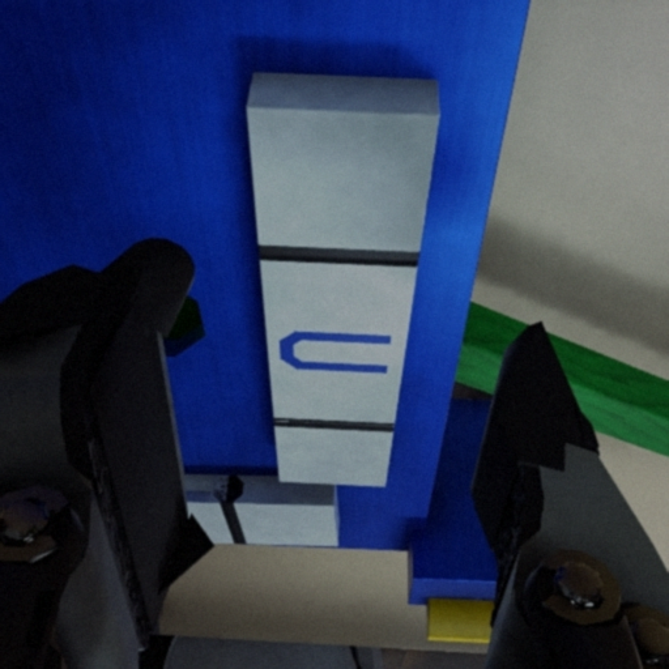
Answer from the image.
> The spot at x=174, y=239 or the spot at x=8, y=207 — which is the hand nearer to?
spot at x=174, y=239
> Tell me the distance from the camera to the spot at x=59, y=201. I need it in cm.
13.9
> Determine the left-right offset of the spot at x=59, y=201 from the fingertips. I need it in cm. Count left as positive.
5.3
